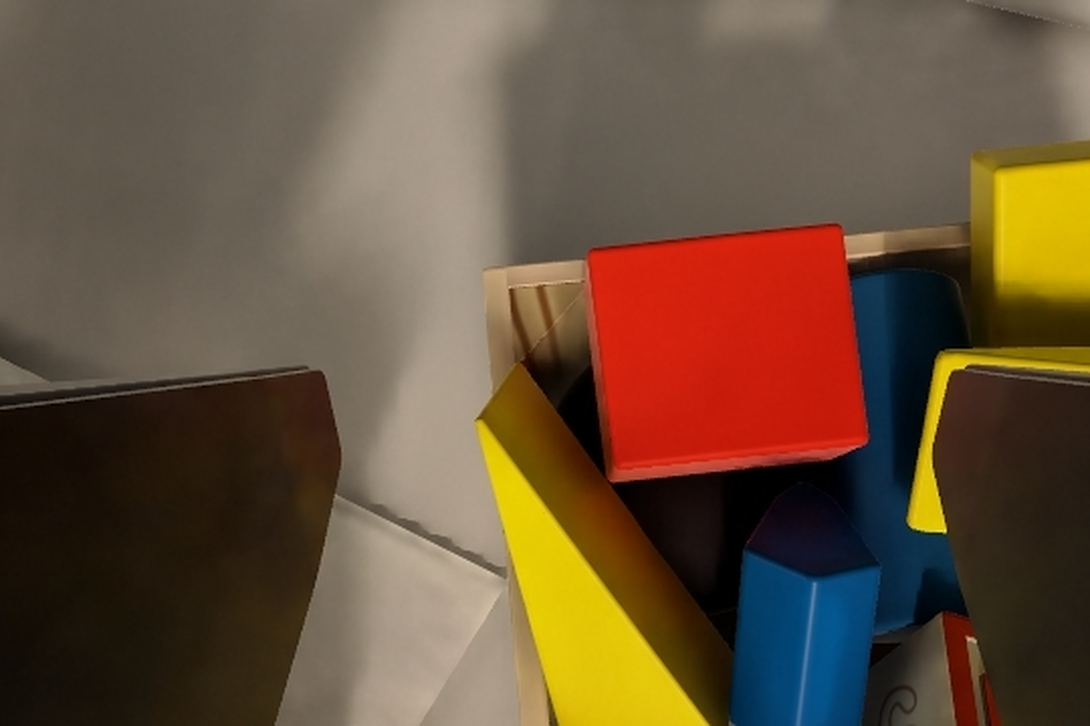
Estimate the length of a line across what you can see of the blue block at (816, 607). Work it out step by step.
Actual span ≈ 2.1 cm
Edge pixels: (739, 600), (875, 613)
Apparent span = √((875 − 739)² + (613 − 600)²) = 137 px
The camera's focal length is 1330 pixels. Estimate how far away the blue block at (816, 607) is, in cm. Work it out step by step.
Depth = focal length × actual span / apparent span = 1330 × 2.1 / 137 = 20.4 cm
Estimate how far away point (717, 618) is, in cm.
26.6
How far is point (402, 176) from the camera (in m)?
0.30
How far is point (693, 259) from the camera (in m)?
0.20
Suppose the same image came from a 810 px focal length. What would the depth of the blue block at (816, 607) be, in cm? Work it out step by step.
Depth = focal length × actual span / apparent span = 810 × 2.1 / 137 = 12.4 cm
